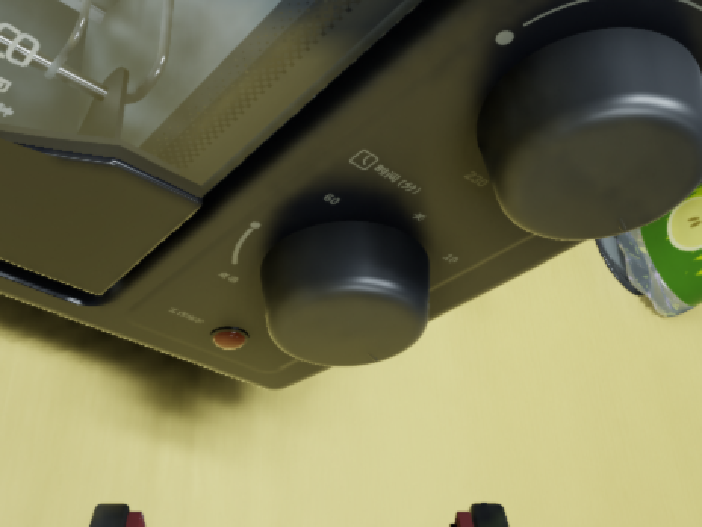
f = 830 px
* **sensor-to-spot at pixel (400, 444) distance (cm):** 30.1
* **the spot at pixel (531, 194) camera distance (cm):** 14.3
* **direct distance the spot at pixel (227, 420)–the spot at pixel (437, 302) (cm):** 8.5
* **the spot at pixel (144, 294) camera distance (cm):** 19.4
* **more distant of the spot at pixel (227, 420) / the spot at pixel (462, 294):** spot at pixel (227, 420)
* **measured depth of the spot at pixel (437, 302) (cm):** 20.2
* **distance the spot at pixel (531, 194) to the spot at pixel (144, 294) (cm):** 9.6
